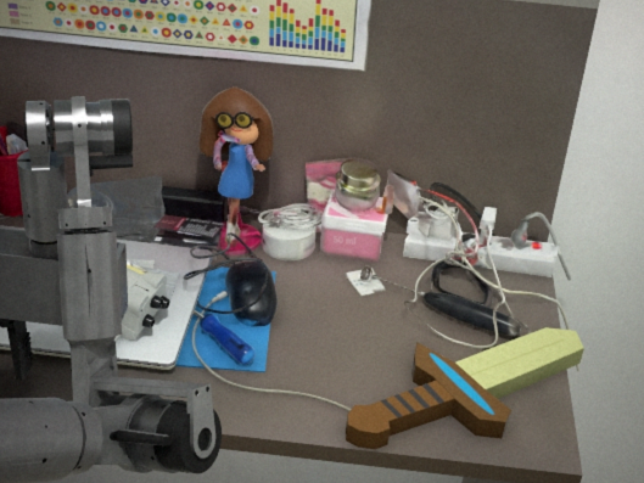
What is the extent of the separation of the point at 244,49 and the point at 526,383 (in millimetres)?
610

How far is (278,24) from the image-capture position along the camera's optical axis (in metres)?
1.308

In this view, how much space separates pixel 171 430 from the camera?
2.611ft

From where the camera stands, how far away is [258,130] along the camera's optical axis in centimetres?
132.0

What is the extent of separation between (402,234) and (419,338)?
249mm

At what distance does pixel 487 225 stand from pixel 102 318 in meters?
0.719

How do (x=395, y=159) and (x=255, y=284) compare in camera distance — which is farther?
(x=395, y=159)

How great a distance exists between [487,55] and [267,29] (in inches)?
12.28

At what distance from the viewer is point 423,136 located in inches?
54.76

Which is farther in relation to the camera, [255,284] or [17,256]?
[255,284]

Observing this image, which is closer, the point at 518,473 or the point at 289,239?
the point at 518,473

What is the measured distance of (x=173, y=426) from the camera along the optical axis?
0.797m

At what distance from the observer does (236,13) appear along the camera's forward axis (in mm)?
1304

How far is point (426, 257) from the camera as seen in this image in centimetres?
144.2

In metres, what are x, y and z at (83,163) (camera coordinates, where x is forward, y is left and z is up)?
(0.841, 0.215, 0.070)

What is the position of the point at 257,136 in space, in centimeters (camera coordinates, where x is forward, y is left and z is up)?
(132.7, 9.2, 14.9)

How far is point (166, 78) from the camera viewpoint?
1.380 meters
